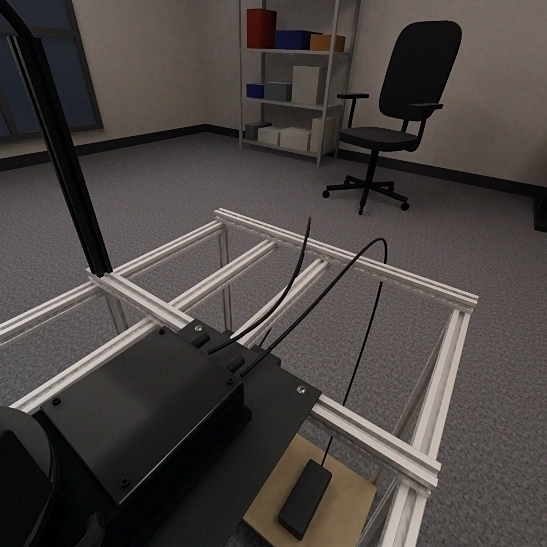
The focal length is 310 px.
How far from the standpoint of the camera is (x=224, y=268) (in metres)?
0.48

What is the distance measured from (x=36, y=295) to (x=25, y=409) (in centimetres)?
134.8

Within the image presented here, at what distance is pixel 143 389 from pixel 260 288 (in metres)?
1.25

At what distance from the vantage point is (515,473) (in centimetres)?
83.8

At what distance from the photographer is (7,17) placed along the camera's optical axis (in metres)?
0.26

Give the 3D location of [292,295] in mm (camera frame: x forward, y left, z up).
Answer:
(434, -27, -30)

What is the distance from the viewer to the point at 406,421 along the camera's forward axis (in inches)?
22.83

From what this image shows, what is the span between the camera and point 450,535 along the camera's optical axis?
722 millimetres

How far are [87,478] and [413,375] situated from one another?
1.12 metres

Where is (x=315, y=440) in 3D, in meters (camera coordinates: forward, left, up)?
(0.889, -0.120, -0.477)

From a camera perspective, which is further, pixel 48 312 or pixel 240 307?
pixel 240 307

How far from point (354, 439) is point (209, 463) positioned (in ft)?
0.39

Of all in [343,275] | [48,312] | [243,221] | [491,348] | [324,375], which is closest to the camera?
[48,312]

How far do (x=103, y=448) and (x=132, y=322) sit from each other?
1.17 metres

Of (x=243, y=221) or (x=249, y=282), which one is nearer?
(x=243, y=221)

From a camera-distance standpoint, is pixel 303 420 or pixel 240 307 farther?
pixel 240 307

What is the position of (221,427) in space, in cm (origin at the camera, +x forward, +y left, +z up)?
(21.4, 3.6, -10.6)

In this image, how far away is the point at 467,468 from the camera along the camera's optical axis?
84.3 cm

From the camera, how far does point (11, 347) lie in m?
1.12

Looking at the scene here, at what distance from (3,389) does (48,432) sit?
1.11 meters

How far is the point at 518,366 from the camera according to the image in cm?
113.7

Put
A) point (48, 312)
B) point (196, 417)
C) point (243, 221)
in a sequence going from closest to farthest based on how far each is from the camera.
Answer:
point (196, 417), point (48, 312), point (243, 221)

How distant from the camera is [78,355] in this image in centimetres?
110.1
